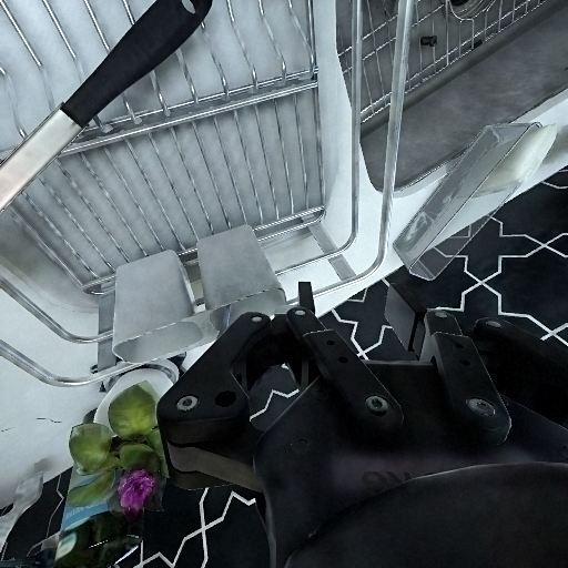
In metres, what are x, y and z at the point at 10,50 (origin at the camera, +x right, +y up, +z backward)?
(-0.196, 0.167, -0.201)

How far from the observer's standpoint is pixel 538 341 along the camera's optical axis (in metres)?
0.10

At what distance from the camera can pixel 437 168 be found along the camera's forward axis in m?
0.43

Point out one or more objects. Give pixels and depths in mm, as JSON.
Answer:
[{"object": "plant", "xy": [114, 436], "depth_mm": 340}, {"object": "utensil holder", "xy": [229, 255], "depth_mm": 275}, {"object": "sink grid", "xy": [432, 41], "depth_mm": 493}, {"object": "black-handled utensil", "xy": [46, 139], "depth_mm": 169}, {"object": "transparent sponge caddy", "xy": [424, 235], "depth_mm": 412}, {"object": "metal dish rack", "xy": [344, 274], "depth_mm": 304}]

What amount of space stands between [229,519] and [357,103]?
1.688 feet

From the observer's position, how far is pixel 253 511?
0.38m

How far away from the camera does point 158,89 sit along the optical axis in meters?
0.20

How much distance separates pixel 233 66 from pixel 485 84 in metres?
0.49

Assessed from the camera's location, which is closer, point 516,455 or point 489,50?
point 516,455

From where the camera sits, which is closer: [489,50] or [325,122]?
[325,122]

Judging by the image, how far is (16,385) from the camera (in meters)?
0.40

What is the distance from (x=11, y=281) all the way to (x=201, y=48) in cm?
30.8

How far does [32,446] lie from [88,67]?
59.9 cm

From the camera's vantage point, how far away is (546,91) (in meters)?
0.42

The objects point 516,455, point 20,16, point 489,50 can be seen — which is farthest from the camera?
point 489,50

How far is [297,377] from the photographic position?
11.6 centimetres

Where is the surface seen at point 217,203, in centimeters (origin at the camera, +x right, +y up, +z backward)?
(-7.6, 9.2, -32.2)

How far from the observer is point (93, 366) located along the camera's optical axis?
1.367 feet
